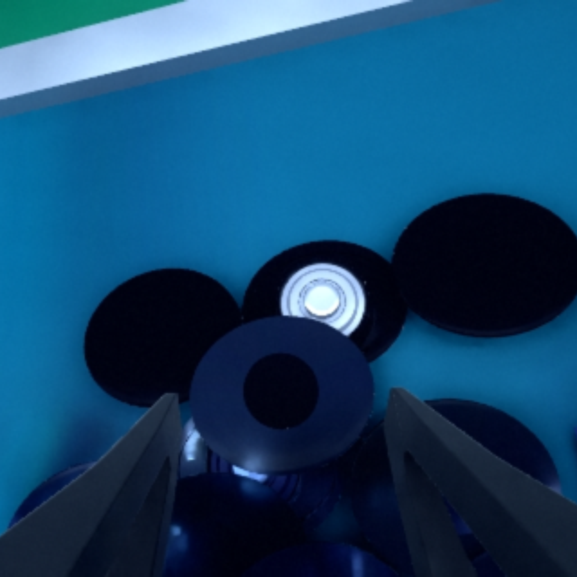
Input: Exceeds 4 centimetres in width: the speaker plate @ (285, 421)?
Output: Yes.
